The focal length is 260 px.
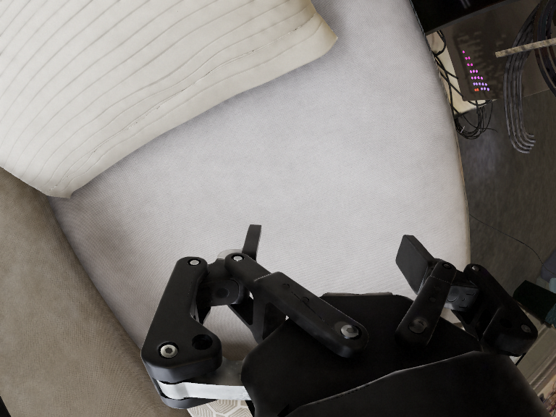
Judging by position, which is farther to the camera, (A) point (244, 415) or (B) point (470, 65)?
(B) point (470, 65)

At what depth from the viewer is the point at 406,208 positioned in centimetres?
32.1

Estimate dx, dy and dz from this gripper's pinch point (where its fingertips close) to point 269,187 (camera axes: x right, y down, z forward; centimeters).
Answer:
(-4.2, -4.0, 12.2)

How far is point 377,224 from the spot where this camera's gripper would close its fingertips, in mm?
180

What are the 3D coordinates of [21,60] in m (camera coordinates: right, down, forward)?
(-0.185, -0.107, 0.100)

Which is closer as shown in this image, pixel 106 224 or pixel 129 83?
pixel 129 83

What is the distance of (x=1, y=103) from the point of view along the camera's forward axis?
0.114 metres

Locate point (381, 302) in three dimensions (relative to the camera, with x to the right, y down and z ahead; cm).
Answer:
(3.9, 3.5, 8.9)

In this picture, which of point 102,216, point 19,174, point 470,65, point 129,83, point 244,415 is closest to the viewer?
point 129,83

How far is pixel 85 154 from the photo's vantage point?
200mm

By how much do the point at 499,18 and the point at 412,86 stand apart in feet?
1.531

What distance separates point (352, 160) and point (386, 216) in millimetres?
90

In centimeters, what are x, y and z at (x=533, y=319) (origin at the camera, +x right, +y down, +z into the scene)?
(136.2, 59.1, 82.0)

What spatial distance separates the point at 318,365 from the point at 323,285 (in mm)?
285

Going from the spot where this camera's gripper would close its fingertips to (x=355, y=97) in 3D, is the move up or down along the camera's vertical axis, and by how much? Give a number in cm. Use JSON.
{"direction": "up", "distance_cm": 14.4}

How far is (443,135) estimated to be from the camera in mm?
311

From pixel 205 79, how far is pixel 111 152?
119mm

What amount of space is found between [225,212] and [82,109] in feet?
0.610

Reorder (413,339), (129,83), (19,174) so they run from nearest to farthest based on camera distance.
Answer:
1. (413,339)
2. (129,83)
3. (19,174)

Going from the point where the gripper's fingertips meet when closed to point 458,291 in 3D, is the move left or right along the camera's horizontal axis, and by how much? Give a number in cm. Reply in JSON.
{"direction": "right", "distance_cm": 5.7}

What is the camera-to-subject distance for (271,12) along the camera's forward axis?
162mm

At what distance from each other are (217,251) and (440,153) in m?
0.330

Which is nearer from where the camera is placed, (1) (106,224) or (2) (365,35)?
(2) (365,35)

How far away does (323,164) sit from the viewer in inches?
11.45

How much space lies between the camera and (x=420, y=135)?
299 millimetres

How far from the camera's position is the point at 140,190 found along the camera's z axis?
0.919ft

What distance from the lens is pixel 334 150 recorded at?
288 mm
